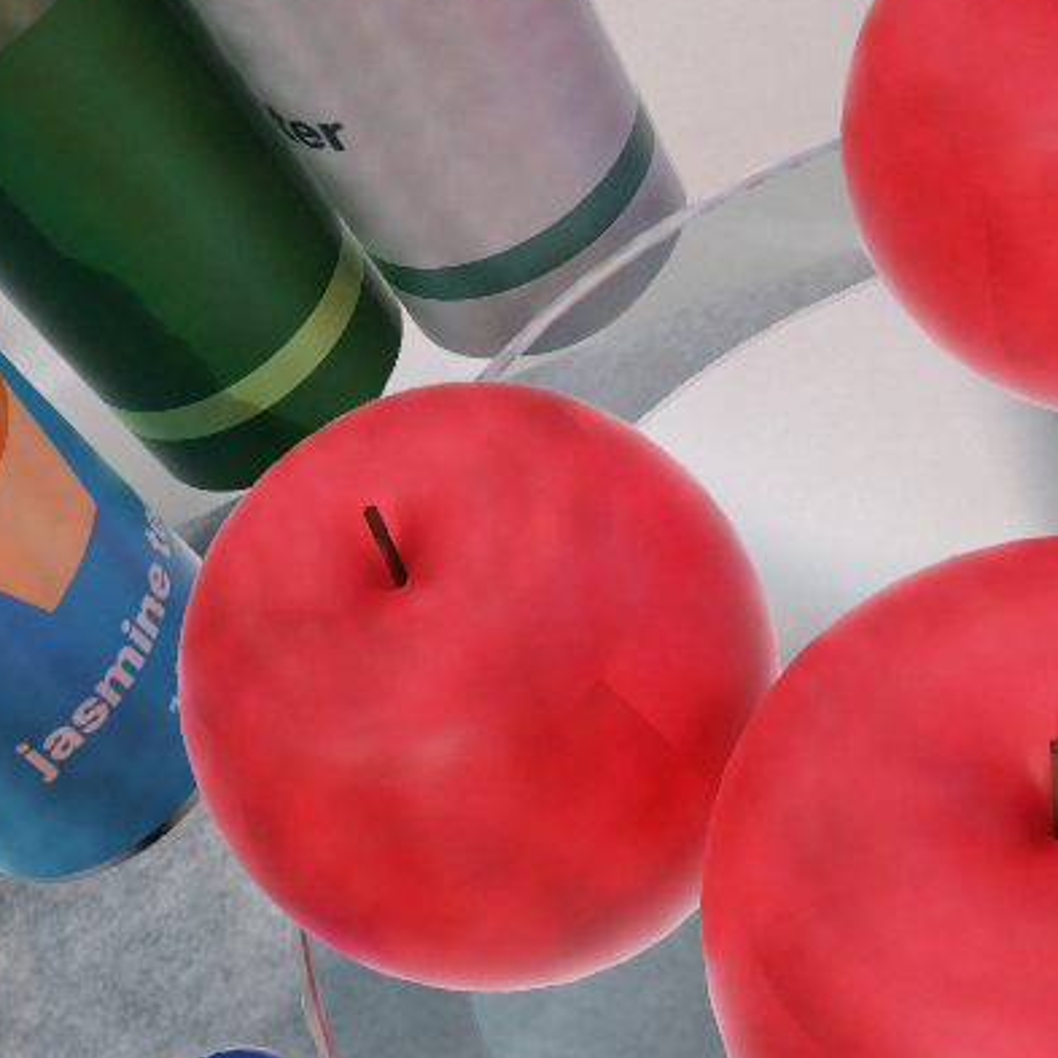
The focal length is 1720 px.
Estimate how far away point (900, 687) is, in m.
0.159
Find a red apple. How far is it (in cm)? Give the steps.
Pixel: (477, 814)
Endpoints: (368, 966), (567, 395)
Span in pixels = √((567 − 368)² + (966 − 395)²) = 605 px
Real span ≈ 7.1 cm
Distance = focal length × real span / span in pixels = 1720 × 7.1 / 605 = 20.2 cm
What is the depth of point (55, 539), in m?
0.261
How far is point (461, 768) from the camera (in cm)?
18.5
